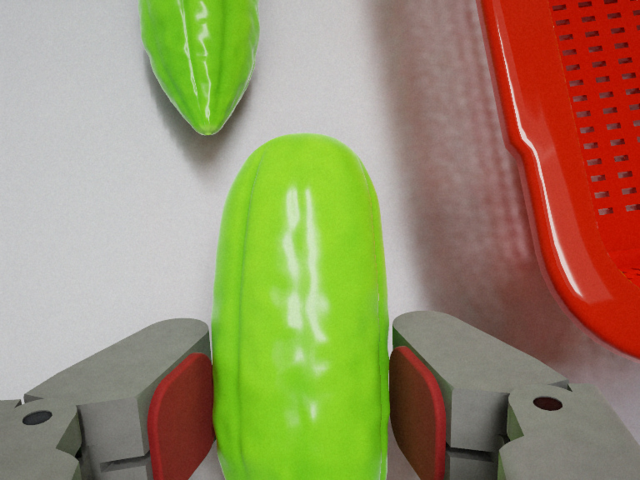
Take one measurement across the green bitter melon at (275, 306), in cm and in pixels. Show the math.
Actual size ≈ 4.9 cm
Endpoints: (211, 307), (388, 305)
Apparent size = √((388 − 211)² + (307 − 305)²) = 177 px
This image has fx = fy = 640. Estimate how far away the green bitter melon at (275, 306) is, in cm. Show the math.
Depth = focal length × actual size ÷ apparent size = 640 × 4.9 ÷ 177 = 17.7 cm
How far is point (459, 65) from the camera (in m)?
0.29
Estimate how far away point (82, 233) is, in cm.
27.4
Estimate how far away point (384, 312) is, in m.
0.18
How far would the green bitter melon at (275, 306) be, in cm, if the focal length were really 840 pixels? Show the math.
Depth = focal length × actual size ÷ apparent size = 840 × 4.9 ÷ 177 = 23.3 cm
